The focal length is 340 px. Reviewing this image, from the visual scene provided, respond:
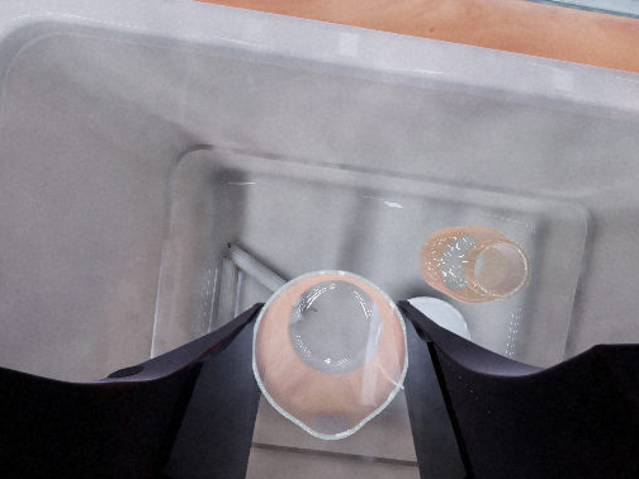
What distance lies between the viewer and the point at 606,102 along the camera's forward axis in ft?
0.32

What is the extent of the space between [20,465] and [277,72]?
111mm

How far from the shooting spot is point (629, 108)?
3.89 inches

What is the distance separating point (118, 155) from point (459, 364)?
0.548 feet

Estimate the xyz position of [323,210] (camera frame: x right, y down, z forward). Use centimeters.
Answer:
(0.5, -1.9, 24.6)

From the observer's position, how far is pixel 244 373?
0.11m

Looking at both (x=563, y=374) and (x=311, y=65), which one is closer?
(x=563, y=374)

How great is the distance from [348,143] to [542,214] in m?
0.15

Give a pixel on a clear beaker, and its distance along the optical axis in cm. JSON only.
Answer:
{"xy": [323, 382], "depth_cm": 15.9}

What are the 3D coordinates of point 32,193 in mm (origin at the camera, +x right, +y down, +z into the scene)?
(-98, -15, 126)

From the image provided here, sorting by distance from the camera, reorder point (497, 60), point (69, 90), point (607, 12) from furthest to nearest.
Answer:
point (607, 12), point (69, 90), point (497, 60)

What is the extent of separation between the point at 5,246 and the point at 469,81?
0.15 metres

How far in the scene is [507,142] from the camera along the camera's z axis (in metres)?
0.14

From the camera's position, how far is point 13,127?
0.12m

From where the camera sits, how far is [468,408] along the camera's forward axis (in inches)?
2.57

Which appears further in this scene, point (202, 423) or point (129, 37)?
point (129, 37)

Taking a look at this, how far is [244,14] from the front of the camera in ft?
0.34

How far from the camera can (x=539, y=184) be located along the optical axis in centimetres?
18.1
